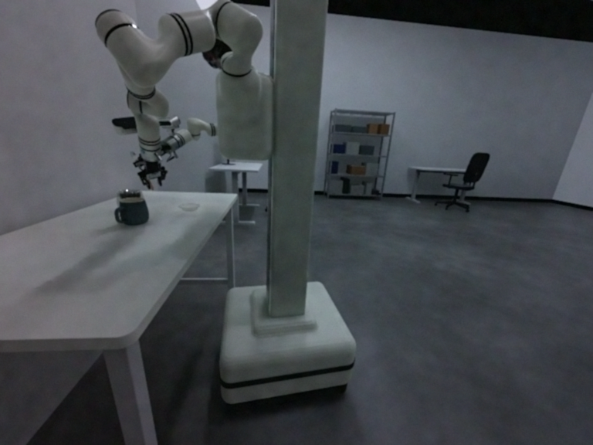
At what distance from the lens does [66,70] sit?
0.97m

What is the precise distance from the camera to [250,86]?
66.8cm

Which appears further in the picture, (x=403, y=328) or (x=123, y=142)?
(x=403, y=328)

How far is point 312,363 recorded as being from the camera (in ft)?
3.09

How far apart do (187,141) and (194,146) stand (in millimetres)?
1674

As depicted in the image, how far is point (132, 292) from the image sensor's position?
0.50 metres

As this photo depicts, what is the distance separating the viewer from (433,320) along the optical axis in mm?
1585

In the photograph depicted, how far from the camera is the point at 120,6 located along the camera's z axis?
1.30 metres

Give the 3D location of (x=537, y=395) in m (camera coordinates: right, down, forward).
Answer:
(1.120, 0.803, 1.118)

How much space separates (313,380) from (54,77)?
1557 millimetres

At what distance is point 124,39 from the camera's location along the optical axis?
0.41m

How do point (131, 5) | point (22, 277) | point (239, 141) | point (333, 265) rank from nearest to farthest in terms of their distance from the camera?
point (22, 277)
point (239, 141)
point (131, 5)
point (333, 265)

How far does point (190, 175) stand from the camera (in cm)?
244.2

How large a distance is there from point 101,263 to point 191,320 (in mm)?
1009

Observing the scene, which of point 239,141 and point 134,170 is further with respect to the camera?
point 134,170

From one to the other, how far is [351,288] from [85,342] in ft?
5.68

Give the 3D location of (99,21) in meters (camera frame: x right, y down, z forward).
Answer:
(-0.327, -0.335, 0.400)
